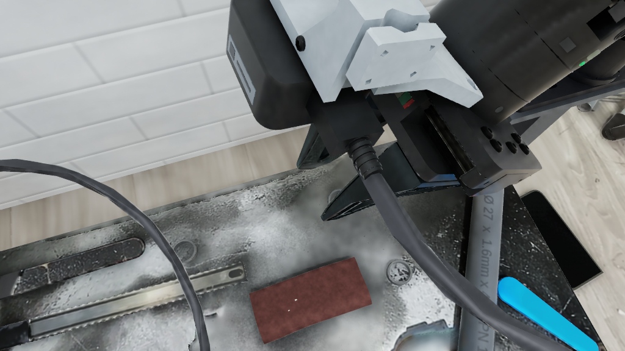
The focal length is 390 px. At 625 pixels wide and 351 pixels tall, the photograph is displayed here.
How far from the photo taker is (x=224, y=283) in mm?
342

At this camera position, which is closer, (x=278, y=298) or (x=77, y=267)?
(x=278, y=298)

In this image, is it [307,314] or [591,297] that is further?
[591,297]

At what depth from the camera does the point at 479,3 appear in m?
0.141

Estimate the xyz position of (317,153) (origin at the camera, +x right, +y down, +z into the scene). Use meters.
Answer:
(0.003, -0.013, 0.223)

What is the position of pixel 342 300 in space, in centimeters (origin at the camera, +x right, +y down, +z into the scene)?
(2.4, 10.3, 32.4)

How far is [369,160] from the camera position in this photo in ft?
0.367

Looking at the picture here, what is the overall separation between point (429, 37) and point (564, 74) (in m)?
0.091

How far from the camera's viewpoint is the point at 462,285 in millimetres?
101

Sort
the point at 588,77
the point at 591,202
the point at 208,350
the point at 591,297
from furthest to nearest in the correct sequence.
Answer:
1. the point at 591,202
2. the point at 591,297
3. the point at 588,77
4. the point at 208,350

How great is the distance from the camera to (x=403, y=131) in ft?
0.512

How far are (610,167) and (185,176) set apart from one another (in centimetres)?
73.8

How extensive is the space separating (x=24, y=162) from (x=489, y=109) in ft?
0.681

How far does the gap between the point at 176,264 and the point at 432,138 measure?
0.148 metres

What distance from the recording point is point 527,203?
651 millimetres

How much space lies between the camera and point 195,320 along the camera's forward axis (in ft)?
0.695

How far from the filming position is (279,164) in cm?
68.1
